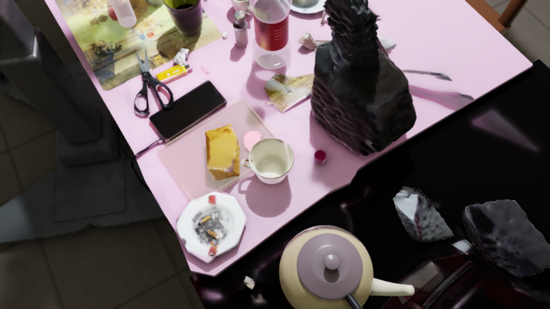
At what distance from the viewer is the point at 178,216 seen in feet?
2.816

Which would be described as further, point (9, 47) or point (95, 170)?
point (95, 170)

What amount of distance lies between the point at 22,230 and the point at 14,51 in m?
0.713

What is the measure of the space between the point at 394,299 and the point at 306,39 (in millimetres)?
611

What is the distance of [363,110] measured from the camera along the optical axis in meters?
0.831

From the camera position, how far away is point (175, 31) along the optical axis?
3.536 feet

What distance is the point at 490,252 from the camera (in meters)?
0.833

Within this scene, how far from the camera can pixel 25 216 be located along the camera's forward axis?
157.6cm

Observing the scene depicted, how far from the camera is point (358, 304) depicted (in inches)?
27.75

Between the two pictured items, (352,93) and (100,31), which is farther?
(100,31)

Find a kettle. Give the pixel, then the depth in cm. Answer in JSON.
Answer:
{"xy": [319, 279], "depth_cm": 71.9}

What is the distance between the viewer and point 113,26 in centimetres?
108.4

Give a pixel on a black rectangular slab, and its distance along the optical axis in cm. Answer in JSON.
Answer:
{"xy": [196, 104], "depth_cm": 97.2}

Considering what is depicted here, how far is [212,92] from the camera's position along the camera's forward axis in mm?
988

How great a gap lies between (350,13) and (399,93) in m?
0.199

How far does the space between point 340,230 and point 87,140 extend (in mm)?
1181

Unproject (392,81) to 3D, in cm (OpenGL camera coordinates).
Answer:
(23.1, 14.4, -84.2)

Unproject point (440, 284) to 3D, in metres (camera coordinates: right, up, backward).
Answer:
(0.320, -0.252, -0.829)

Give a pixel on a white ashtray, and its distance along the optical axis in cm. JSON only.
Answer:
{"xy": [232, 229], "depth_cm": 85.1}

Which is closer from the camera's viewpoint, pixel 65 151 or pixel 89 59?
pixel 89 59
